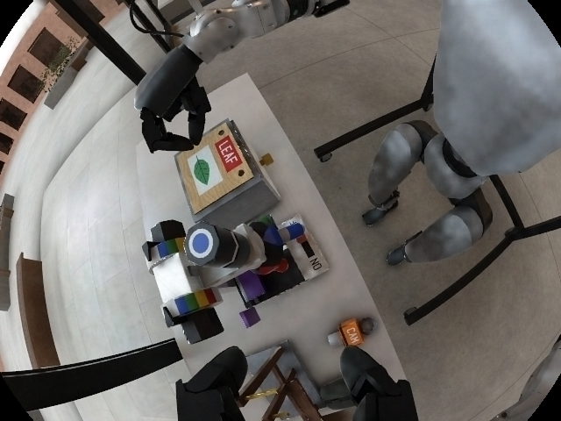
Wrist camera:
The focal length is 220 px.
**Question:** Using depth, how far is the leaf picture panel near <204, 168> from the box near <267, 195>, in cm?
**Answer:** 10.9

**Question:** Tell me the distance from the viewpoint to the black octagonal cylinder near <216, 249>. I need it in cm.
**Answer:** 14.1

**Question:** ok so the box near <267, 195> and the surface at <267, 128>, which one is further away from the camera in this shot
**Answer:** surface at <267, 128>

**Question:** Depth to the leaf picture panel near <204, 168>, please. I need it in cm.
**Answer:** 32.7

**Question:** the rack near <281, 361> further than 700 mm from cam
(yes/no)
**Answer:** No

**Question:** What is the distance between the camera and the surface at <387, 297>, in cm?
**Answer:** 94.7

